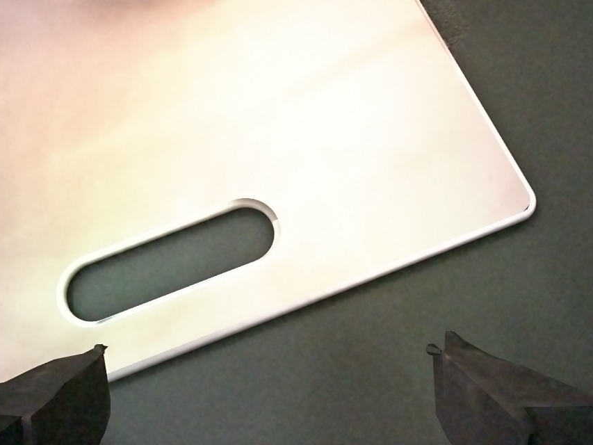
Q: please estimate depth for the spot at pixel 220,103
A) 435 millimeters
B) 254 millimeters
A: B
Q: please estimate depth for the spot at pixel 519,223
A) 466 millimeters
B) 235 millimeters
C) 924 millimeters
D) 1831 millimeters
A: B
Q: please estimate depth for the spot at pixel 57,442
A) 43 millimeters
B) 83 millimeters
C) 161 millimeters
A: B
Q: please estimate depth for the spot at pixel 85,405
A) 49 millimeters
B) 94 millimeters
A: B
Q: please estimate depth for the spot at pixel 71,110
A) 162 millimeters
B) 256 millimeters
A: B
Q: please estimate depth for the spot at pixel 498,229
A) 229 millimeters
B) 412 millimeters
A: A
